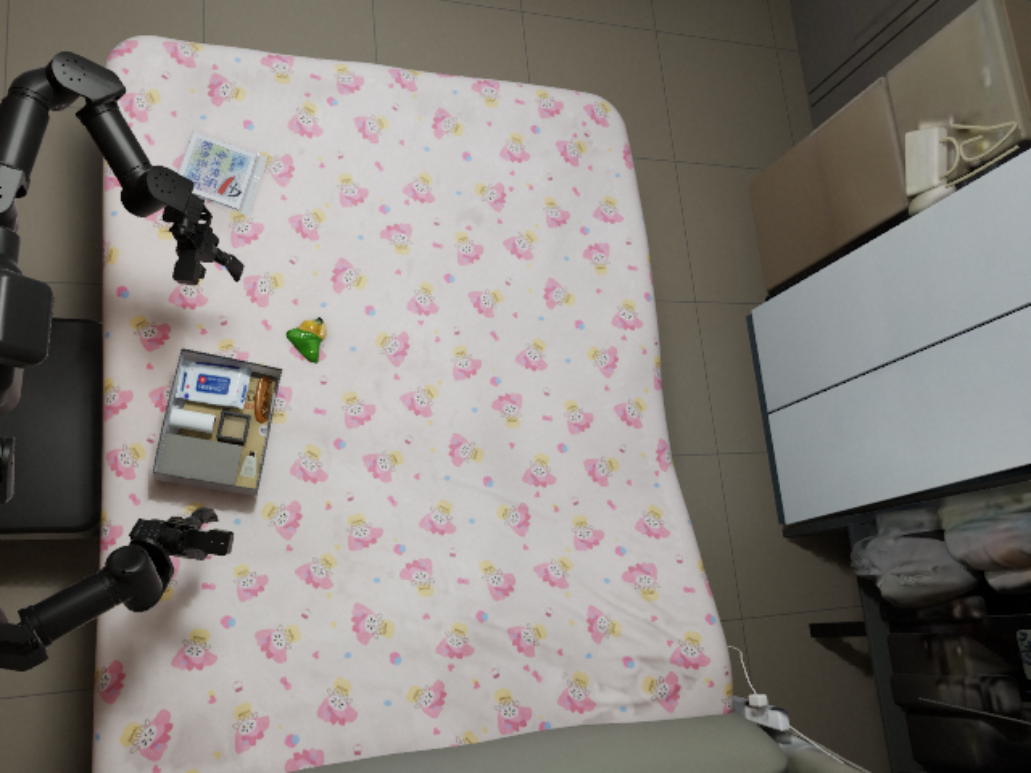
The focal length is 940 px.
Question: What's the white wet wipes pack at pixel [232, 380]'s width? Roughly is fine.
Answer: 0.1 m

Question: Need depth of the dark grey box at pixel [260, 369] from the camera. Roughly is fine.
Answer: 2.3 m

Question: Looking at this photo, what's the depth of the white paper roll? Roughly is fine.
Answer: 2.2 m

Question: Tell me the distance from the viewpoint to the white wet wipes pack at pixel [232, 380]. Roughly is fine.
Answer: 2.3 m

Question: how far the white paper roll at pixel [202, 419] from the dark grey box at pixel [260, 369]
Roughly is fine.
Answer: 0.2 m

